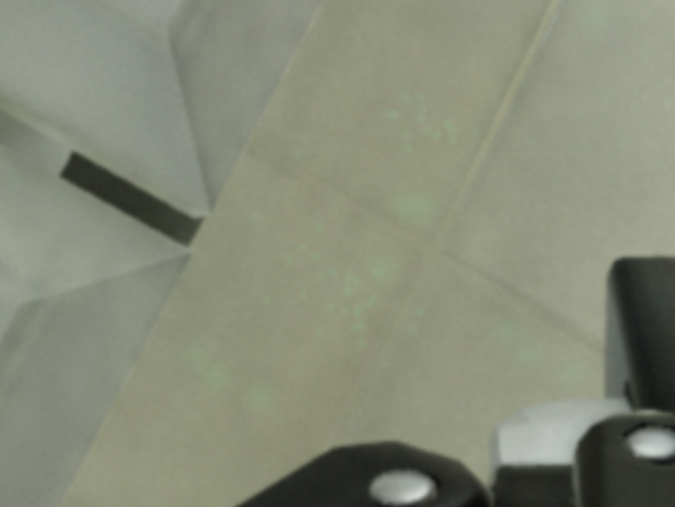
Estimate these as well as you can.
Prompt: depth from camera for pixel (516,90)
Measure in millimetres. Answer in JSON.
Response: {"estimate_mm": 520}

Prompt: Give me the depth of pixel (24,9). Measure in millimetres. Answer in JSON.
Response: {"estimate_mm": 172}

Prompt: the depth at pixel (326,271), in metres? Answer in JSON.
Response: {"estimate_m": 0.499}

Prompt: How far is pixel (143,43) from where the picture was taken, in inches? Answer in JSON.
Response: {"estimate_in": 6.9}

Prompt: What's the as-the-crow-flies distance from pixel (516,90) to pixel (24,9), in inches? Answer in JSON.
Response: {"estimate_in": 14.1}

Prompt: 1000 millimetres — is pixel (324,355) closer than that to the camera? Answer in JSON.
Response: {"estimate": true}

